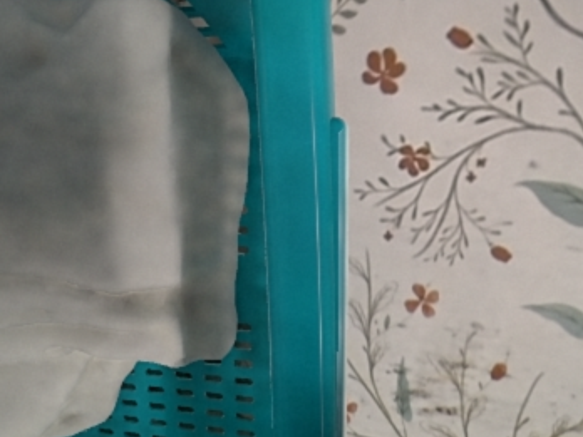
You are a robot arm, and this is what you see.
1. Checking: how far is the point at 30,19 from my camera right now, in metres?
~0.134 metres
2. How far is the point at 183,231 from where the picture was taken, in metres?
~0.166 metres
3. depth check: the point at 220,374 beyond the point at 426,20?
Yes
4. How far is it from the point at 220,374 over to the point at 30,19, in metres?
~0.159 metres
5. What depth does the camera see the point at 449,121 at, in metres?
~0.179 metres
